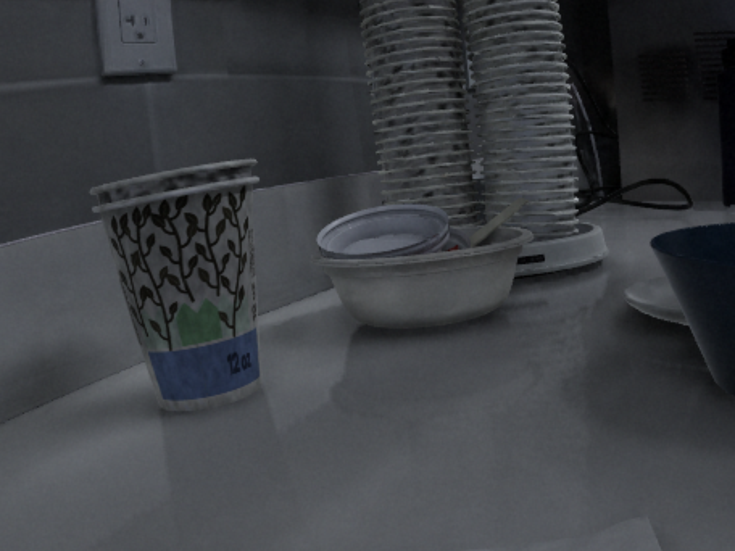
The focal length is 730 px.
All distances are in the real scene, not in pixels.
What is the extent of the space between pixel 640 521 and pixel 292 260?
0.483 metres

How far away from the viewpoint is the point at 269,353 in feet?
1.545

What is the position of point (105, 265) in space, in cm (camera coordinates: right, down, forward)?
(-17.7, -1.2, 47.8)

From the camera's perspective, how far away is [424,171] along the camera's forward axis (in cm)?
63.6

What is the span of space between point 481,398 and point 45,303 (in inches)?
11.03

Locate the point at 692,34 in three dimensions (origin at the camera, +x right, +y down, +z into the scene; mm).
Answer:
(578, -467, 1224)

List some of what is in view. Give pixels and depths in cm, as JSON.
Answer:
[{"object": "paper cup", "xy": [191, 218], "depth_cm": 34.9}, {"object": "white bowl", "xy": [361, 290], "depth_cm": 47.3}]

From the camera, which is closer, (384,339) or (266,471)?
(266,471)

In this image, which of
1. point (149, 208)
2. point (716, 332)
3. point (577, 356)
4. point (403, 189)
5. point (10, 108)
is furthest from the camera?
point (403, 189)

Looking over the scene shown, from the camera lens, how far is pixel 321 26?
71.4cm

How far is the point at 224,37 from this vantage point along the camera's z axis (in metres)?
0.602

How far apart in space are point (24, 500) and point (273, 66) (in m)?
0.471

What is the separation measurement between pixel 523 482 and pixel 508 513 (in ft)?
0.073

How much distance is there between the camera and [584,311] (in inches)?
18.80

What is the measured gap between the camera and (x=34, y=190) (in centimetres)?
45.2

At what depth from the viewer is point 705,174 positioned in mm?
1260

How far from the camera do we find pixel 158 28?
533 millimetres

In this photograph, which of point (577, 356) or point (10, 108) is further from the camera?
point (10, 108)
